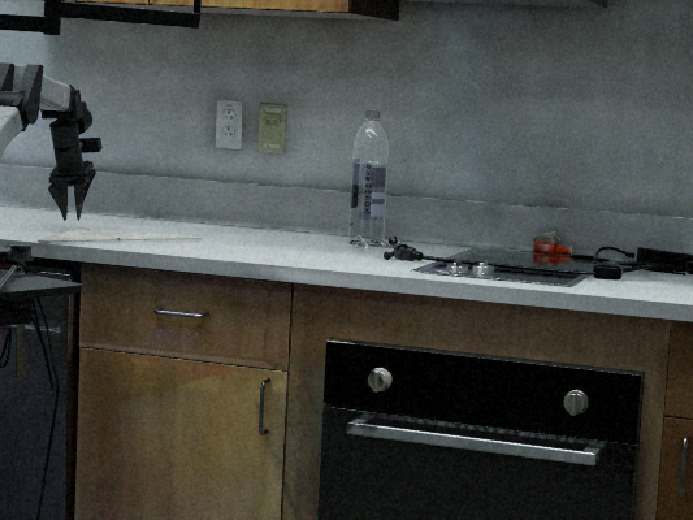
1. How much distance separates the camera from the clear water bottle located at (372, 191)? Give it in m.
roughly 3.41 m
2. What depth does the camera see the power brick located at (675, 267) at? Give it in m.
roughly 3.24 m
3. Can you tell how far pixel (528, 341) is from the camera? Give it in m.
roughly 2.90 m
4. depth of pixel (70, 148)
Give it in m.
roughly 3.36 m
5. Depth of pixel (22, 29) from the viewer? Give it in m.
roughly 2.42 m
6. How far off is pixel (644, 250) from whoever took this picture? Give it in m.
roughly 3.32 m
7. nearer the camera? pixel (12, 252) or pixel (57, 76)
pixel (12, 252)
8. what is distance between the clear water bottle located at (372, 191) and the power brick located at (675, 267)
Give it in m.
roughly 0.66 m
